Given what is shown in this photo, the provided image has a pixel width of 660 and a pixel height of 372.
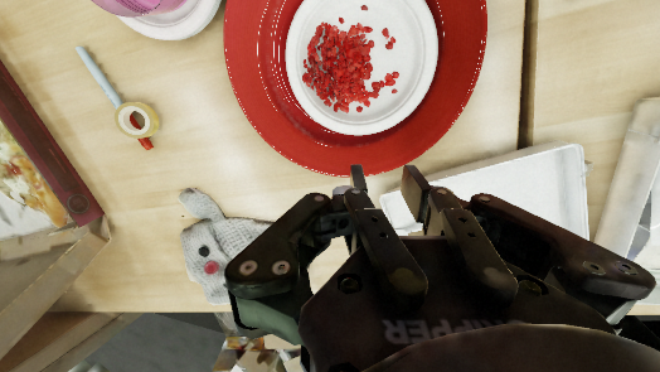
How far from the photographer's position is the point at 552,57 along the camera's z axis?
0.229m

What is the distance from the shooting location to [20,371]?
45.4 centimetres

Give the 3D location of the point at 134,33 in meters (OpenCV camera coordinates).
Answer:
(-0.234, -0.185, 0.292)

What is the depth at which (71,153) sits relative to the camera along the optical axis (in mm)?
389

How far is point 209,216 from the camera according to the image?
1.245ft

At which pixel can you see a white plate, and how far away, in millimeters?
(386, 5), 228 millimeters

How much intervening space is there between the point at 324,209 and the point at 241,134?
25.3 centimetres

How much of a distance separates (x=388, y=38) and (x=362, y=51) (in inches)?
1.13

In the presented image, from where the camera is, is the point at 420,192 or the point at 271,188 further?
the point at 271,188

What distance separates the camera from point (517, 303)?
0.231 ft

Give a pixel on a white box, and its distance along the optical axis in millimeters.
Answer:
(615,233), 268 millimeters

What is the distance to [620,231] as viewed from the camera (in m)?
0.262

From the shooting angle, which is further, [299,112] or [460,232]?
[299,112]

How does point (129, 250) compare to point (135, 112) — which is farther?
point (129, 250)

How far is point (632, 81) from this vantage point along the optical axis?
0.226 metres

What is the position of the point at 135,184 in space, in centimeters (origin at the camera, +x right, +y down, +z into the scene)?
(-30.2, -0.4, 39.3)

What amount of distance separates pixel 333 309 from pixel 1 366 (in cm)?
73.8

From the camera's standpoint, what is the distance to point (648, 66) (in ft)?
0.717

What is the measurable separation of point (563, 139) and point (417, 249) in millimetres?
287
